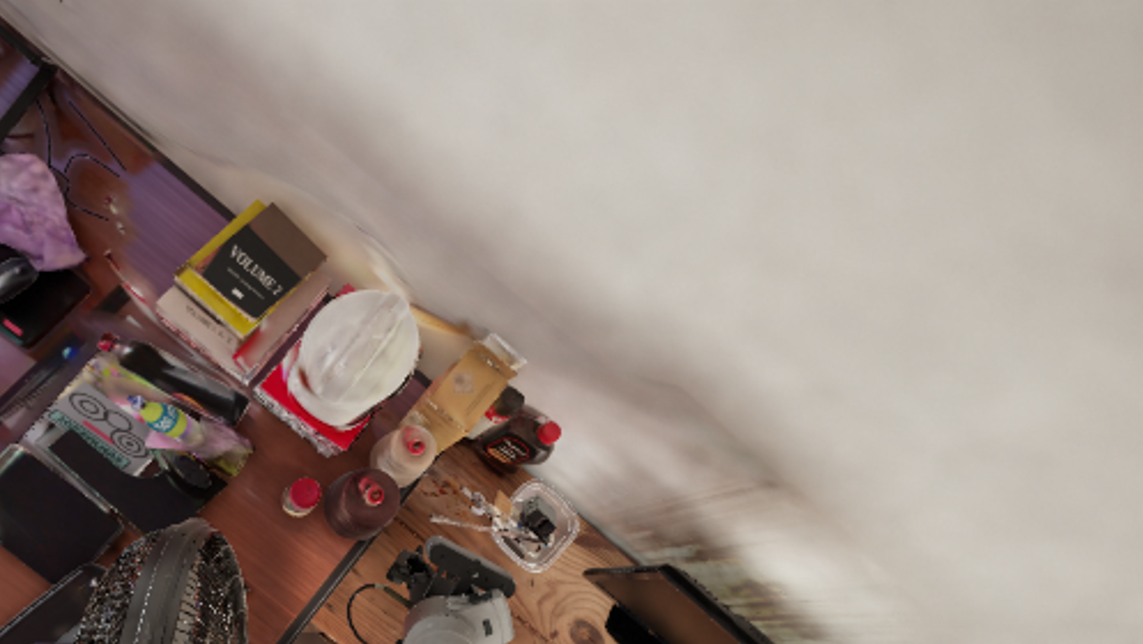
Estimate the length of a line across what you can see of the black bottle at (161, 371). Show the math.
Real span: about 27.3 cm
Edges: (112, 344), (243, 416)
Apparent span = sqrt((243 - 112)^2 + (416 - 344)^2) = 149 px
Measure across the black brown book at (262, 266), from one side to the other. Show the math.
Real span: about 15.1 cm
Edges: (234, 234), (287, 294)
Apparent span = sqrt((287 - 234)^2 + (294 - 234)^2) = 80 px
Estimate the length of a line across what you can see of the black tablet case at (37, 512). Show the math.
Real span: about 15.7 cm
Edges: (8, 551), (64, 478)
Apparent span = sqrt((64 - 8)^2 + (551 - 478)^2) = 92 px
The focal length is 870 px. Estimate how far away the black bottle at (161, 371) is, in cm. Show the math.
Distance from the camera = focal length * real span / apparent span = 870 * 27.3 / 149 = 159.4 cm
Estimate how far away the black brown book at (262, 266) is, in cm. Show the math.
Distance from the camera = focal length * real span / apparent span = 870 * 15.1 / 80 = 164.2 cm
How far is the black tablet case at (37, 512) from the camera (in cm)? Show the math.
Distance from the camera = focal length * real span / apparent span = 870 * 15.7 / 92 = 148.5 cm
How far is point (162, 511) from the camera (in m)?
1.64
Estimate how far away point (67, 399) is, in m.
1.62
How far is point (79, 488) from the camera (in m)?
1.60
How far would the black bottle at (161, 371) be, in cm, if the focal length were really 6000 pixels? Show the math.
Distance from the camera = focal length * real span / apparent span = 6000 * 27.3 / 149 = 1099.3 cm
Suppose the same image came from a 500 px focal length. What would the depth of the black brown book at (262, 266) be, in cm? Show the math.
Distance from the camera = focal length * real span / apparent span = 500 * 15.1 / 80 = 94.4 cm
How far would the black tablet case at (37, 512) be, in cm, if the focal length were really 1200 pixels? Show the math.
Distance from the camera = focal length * real span / apparent span = 1200 * 15.7 / 92 = 204.8 cm
